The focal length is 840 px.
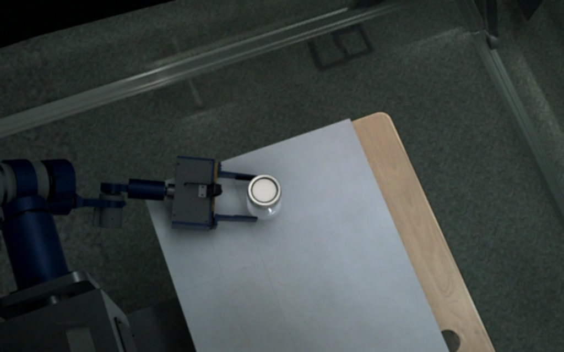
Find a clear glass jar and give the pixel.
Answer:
[262, 215]

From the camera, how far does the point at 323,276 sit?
1.830 m

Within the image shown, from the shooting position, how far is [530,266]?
97.04 inches

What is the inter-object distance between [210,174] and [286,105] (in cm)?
82.9

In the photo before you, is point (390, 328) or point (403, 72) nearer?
point (390, 328)

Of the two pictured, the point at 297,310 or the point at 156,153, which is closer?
the point at 297,310

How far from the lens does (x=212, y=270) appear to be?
5.995 feet

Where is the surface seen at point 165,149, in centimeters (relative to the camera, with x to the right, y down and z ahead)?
(-35.5, -8.1, 255.1)

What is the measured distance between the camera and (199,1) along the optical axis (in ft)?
8.909

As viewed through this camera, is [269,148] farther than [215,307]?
Yes

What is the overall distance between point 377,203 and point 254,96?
0.847m

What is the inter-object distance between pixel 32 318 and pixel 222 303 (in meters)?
0.664

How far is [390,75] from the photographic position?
2650 mm

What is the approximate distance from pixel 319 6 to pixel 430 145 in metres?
0.586

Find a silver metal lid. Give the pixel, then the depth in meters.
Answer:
(264, 194), 1.777 meters

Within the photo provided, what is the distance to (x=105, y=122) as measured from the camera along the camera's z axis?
2574 mm

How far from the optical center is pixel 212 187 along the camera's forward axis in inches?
70.46

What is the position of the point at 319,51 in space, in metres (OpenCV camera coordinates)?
(0.120, -0.396, 2.670)

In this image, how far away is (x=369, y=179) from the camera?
6.245 feet
